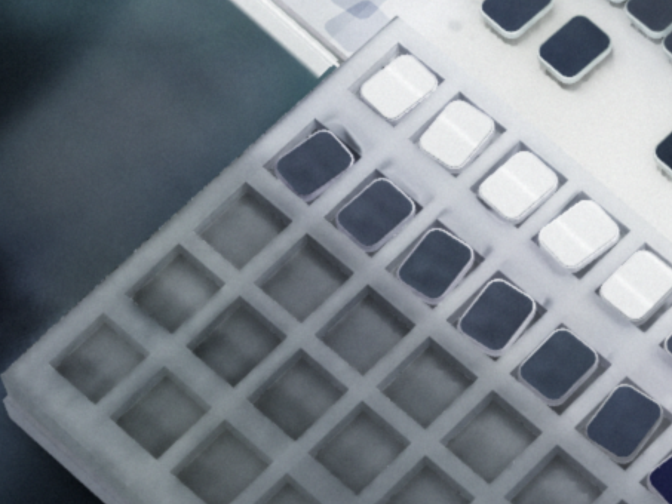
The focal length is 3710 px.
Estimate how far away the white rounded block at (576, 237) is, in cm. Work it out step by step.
Real size ≈ 4.7 cm
Opposite edges: (552, 256), (607, 215)
Size in the image = √((607 - 552)² + (256 - 215)²) = 69 px
Distance = focal length · real size / size in the image = 3710 · 4.7 / 69 = 252.7 cm
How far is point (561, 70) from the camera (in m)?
2.558
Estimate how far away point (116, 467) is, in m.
2.349
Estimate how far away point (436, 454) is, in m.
2.345
